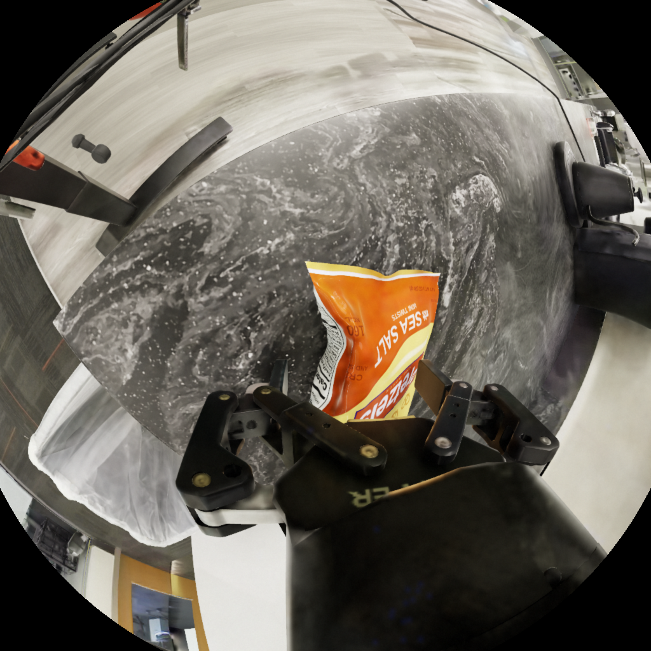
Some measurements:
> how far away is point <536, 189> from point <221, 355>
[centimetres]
45.6
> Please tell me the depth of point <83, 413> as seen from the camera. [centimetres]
37.3
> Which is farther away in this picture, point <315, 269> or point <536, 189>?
point <536, 189>
